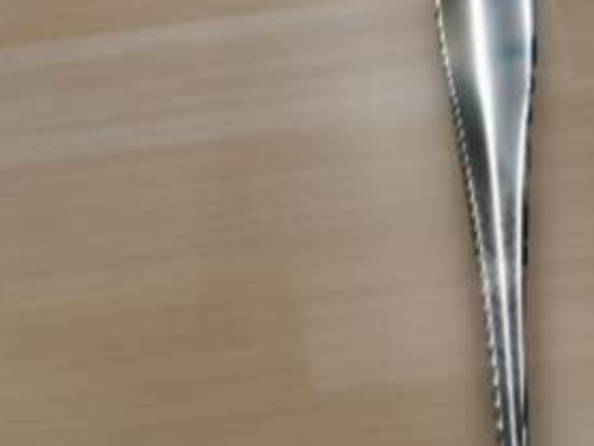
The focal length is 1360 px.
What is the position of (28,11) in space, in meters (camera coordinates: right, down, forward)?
(-0.056, -0.044, 0.282)

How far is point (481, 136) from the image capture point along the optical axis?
10.44 inches

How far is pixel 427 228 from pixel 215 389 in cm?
5.1

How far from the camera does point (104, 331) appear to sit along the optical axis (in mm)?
263

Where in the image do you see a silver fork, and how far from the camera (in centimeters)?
(500, 78), 26.8 centimeters

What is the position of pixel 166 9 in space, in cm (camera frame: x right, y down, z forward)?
(-2.7, -4.4, 28.1)

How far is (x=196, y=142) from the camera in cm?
27.2

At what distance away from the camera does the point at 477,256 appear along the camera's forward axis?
0.849ft

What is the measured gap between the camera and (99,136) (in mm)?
274

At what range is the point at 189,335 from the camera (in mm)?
262

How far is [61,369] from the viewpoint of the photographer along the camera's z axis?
0.856ft

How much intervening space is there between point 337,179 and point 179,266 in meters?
0.036

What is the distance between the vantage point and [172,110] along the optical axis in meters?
0.275
